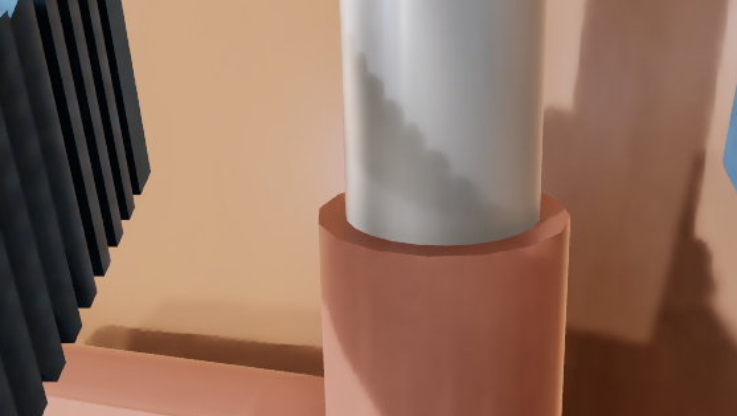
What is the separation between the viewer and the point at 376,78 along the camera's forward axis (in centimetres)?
9.8

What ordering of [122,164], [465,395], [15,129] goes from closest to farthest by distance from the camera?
[15,129] → [122,164] → [465,395]

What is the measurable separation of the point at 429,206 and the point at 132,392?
0.206 feet

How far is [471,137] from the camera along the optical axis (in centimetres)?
9.7

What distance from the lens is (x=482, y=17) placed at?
0.09 meters

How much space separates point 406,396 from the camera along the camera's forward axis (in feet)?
0.34

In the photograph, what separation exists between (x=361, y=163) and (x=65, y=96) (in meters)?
0.04

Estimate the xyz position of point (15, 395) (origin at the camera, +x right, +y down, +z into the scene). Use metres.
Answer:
(-0.022, 0.012, 0.062)

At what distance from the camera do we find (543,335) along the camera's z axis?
105 mm

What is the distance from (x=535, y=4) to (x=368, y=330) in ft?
0.12

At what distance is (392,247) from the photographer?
10.0 cm

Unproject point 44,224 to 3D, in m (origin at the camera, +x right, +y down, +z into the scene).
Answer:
(-0.021, 0.001, 0.065)

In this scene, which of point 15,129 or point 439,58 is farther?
point 439,58

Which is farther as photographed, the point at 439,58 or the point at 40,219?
the point at 439,58

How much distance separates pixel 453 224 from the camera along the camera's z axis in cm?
10.0

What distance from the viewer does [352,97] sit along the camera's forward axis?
0.10 m

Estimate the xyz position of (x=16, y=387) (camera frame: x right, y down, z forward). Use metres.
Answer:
(-0.022, 0.011, 0.062)

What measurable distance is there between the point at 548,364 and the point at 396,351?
1.7 cm

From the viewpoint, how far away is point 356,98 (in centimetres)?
10.1

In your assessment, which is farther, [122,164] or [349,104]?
[349,104]

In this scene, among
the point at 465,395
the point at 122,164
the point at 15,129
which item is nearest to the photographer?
the point at 15,129

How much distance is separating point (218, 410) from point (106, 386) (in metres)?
0.02

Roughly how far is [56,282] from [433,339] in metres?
0.04
